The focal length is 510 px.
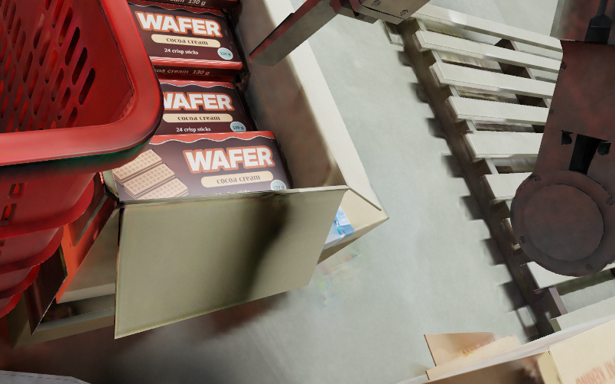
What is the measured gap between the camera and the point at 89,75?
308 mm

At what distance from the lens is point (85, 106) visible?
317 mm

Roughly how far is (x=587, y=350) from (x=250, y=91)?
1.628 feet

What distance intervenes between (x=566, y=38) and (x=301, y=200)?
260 millimetres

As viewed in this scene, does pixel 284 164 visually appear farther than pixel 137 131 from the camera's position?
Yes

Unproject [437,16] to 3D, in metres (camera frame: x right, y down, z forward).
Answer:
(0.430, -0.580, 1.686)

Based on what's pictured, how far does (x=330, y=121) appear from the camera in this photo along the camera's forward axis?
576mm

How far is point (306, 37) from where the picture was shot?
0.358 meters

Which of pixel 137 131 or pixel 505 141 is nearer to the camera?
pixel 137 131

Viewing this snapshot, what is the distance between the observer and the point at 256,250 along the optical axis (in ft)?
1.533

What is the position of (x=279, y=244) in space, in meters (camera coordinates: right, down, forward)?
(-0.026, 0.049, 0.482)

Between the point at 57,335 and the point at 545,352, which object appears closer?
the point at 545,352

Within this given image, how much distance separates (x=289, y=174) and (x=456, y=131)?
1094 millimetres

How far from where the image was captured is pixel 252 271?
48.2 centimetres

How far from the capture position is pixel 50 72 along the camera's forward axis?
360 millimetres

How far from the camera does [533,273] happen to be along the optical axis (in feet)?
4.251

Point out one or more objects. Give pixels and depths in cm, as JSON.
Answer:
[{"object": "wafer pack", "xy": [235, 79], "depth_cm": 61.0}]

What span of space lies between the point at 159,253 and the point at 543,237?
275mm
